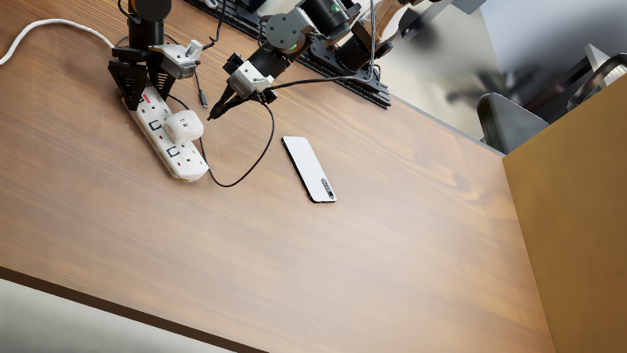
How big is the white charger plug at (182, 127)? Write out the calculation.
Physical size ≈ 6.5 cm
Endpoints: (167, 137), (199, 118)
Size in the image = √((199 - 167)² + (137 - 118)²) = 37 px
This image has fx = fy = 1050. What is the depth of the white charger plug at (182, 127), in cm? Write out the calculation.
Distance = focal length · physical size / size in the image = 1050 · 6.5 / 37 = 184.5 cm
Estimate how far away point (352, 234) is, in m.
1.96
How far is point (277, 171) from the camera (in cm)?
192.2
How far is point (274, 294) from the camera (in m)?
1.72
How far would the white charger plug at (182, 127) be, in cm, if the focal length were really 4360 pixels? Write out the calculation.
Distance = focal length · physical size / size in the image = 4360 · 6.5 / 37 = 765.9 cm
